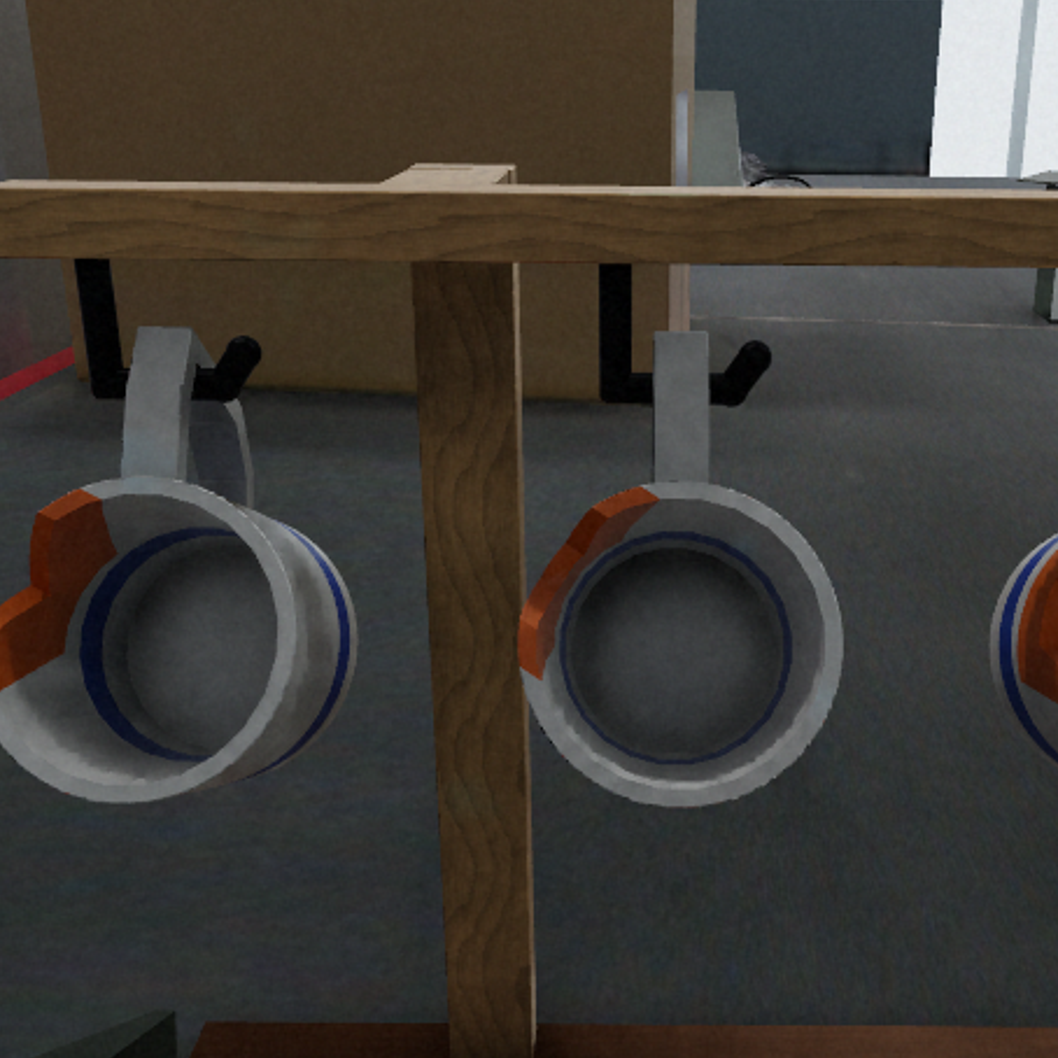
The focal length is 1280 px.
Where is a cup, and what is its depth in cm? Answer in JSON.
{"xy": [649, 669], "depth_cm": 27.1}
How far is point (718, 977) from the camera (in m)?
0.388
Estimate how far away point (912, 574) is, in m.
0.693
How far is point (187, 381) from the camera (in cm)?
23.1
